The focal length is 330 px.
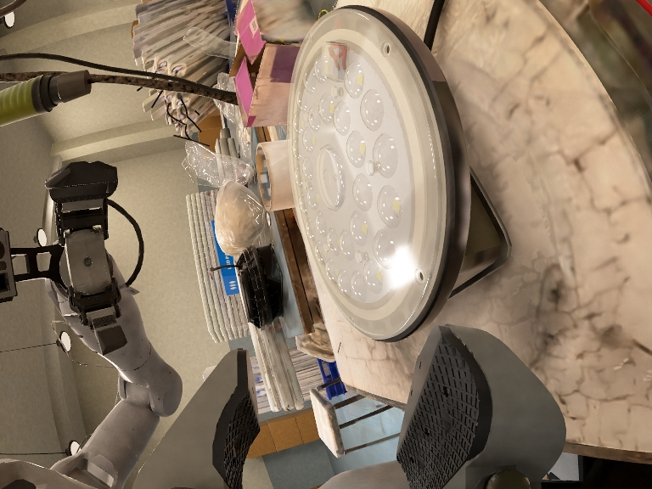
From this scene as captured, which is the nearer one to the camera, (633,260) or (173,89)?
(633,260)

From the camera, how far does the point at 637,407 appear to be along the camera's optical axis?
77mm

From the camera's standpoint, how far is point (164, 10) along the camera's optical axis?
3.299ft

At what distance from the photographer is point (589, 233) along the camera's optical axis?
98 mm

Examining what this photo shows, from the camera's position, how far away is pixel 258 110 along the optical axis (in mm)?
373

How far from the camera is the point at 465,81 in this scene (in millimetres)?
141

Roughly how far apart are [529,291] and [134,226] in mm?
349

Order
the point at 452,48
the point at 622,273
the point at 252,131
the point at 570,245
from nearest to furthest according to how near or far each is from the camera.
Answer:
the point at 622,273 → the point at 570,245 → the point at 452,48 → the point at 252,131

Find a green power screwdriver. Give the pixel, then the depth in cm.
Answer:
[16, 96], 17.6 cm

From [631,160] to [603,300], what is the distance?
0.053 meters

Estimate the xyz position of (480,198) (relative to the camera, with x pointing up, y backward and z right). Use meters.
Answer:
(0.022, -0.146, 0.073)

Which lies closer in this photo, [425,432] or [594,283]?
[425,432]

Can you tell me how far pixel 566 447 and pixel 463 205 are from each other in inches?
5.59

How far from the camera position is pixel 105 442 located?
0.390 metres

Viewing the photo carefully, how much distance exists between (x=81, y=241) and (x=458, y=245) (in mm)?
289

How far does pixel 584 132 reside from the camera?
9.1 centimetres

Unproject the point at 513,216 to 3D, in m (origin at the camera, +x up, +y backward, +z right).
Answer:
(0.012, -0.134, 0.085)

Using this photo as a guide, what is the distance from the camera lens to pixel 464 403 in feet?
0.174
